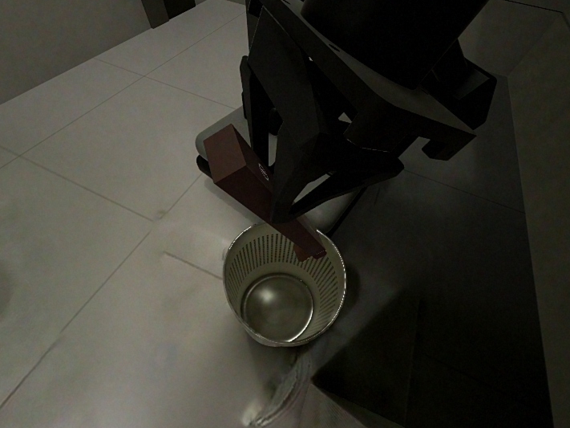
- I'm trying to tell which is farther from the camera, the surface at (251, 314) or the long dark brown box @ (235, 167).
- the surface at (251, 314)
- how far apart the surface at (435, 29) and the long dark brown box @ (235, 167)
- roughly 86 millimetres
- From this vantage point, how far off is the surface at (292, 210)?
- roughly 146 millimetres
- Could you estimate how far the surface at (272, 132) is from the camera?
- roughly 652 millimetres
